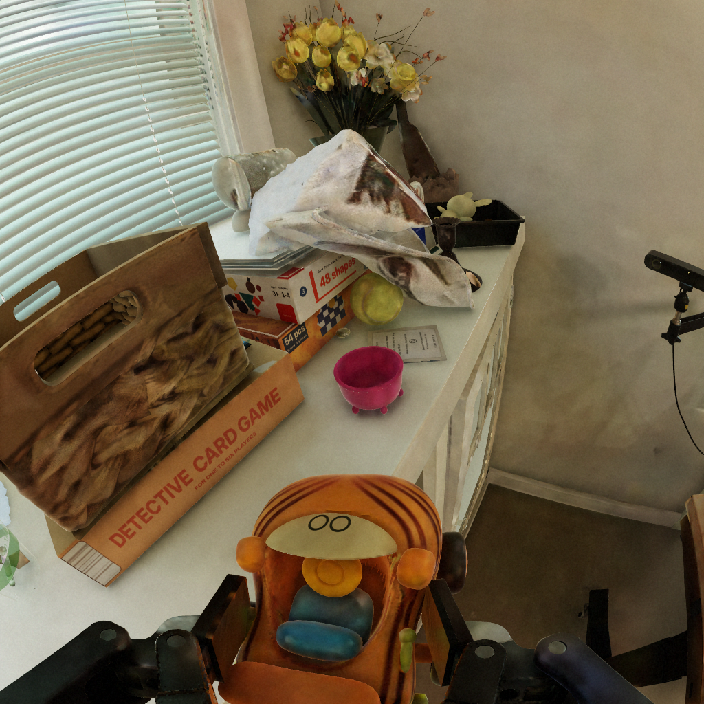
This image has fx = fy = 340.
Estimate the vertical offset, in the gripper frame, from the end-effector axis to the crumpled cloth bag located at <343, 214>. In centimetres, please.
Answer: Shift 22.2 centimetres up.
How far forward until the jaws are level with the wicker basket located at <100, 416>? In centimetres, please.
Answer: Close to 4.3 centimetres.
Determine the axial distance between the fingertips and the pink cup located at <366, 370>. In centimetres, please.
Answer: 20.5 centimetres along the approach axis.
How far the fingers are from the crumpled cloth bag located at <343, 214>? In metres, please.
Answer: That's about 0.276 metres.
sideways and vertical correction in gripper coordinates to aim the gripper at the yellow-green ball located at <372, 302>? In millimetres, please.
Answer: It's 28 millimetres right and 159 millimetres up.
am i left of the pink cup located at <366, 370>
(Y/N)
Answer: Y
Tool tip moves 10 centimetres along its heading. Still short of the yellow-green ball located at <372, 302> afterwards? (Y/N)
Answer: Y
